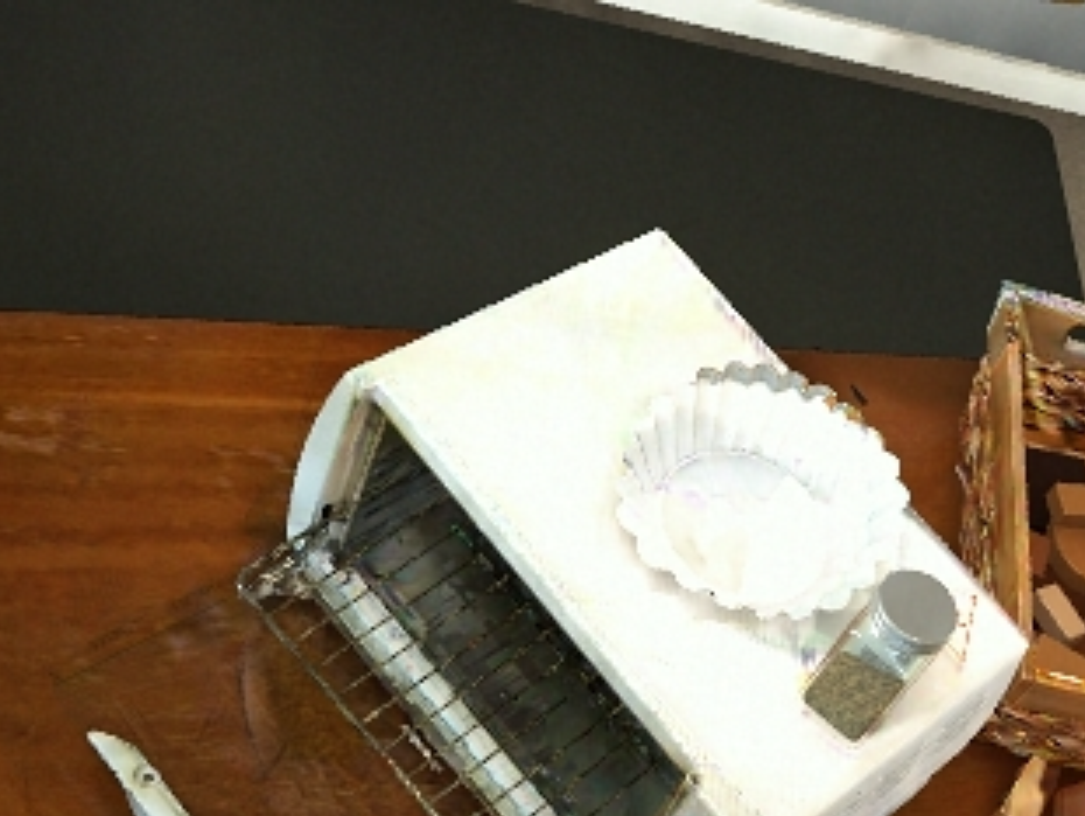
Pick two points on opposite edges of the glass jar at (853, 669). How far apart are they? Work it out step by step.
Physical span ≈ 4.3 cm
Endpoints: (829, 649), (895, 704)
Apparent span = √((895 - 829)² + (704 - 649)²) = 86 px
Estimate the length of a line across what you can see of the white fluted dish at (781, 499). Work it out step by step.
Physical span ≈ 15.4 cm
Endpoints: (634, 425), (892, 555)
Apparent span = √((892 - 634)² + (555 - 425)²) = 289 px
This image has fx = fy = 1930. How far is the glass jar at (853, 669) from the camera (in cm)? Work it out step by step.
Depth = focal length × physical span / apparent span = 1930 × 4.3 / 86 = 96.5 cm
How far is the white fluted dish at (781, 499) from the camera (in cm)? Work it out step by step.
Depth = focal length × physical span / apparent span = 1930 × 15.4 / 289 = 102.8 cm
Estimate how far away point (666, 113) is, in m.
2.613
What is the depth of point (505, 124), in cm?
249.6
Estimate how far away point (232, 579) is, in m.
1.158
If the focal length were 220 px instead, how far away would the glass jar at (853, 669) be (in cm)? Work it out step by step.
Depth = focal length × physical span / apparent span = 220 × 4.3 / 86 = 11.0 cm
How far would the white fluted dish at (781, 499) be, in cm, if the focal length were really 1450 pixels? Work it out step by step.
Depth = focal length × physical span / apparent span = 1450 × 15.4 / 289 = 77.3 cm
